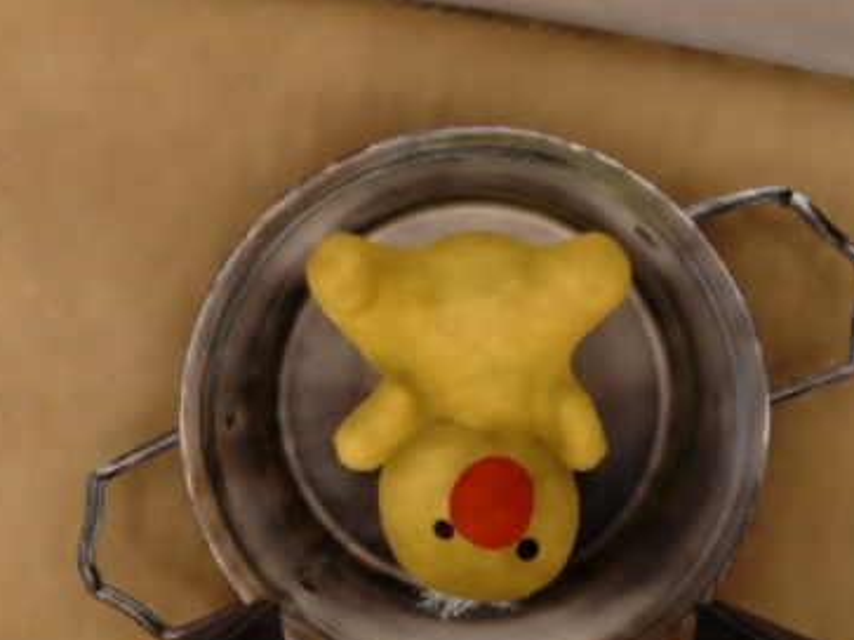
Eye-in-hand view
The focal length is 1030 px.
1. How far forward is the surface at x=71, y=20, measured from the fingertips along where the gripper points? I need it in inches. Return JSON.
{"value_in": 4}
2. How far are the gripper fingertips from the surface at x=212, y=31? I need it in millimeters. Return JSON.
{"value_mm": 127}
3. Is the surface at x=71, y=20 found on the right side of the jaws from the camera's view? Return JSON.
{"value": false}
